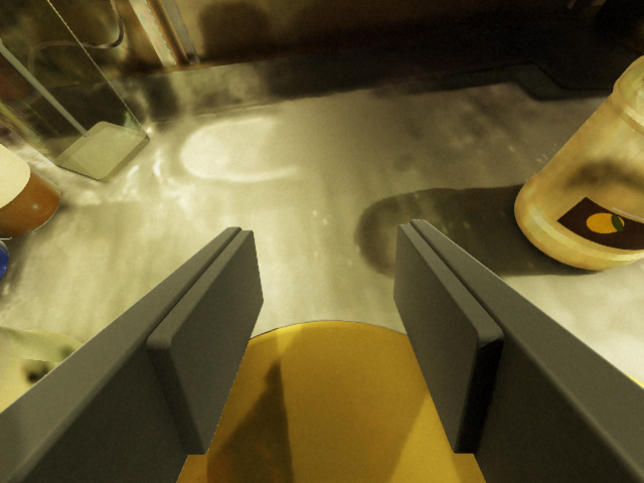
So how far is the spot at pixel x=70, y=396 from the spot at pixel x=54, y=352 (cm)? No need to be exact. 22 cm
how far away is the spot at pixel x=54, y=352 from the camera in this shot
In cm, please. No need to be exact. 18 cm
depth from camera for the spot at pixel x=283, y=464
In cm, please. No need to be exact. 5 cm
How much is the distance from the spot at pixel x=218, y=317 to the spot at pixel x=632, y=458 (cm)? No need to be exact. 5 cm
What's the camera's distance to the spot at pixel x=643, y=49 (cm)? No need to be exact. 35 cm
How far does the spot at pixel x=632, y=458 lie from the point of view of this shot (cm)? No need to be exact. 2 cm
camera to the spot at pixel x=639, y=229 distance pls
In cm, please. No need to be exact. 17 cm
